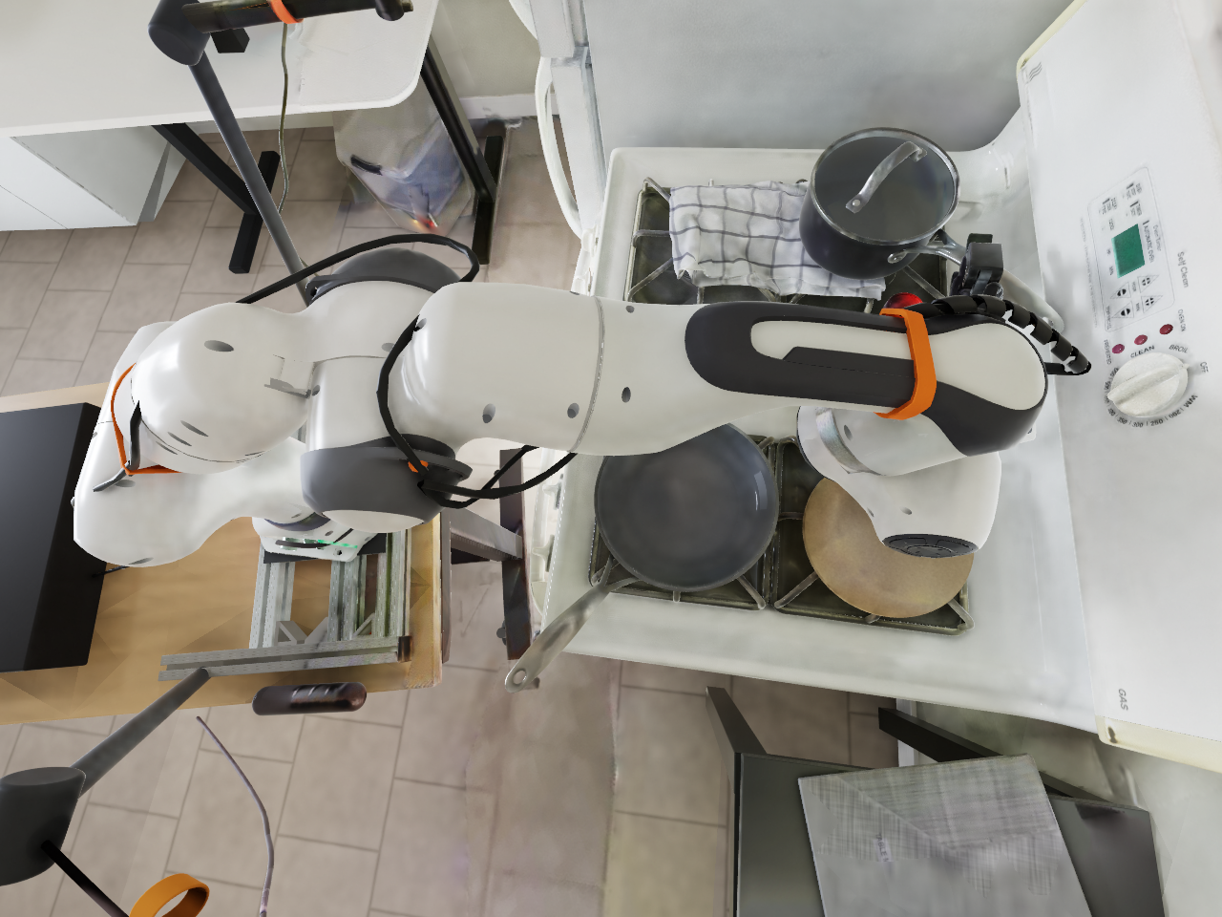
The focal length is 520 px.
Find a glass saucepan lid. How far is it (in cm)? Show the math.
Location: (883, 202)
Endpoints: (809, 186), (960, 186)
Size in the image = 960 − 809 = 151 px
Actual size ≈ 17.1 cm
Distance = focal length × actual size / size in the image = 520 × 17.1 / 151 = 58.9 cm
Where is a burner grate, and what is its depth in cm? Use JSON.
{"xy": [647, 180], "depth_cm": 76.9}
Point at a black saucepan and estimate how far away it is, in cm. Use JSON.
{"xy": [850, 252], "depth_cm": 62.7}
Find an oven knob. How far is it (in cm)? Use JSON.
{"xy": [1158, 377], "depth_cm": 42.3}
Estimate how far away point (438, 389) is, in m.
0.308
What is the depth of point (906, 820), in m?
0.677
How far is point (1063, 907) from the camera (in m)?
0.635
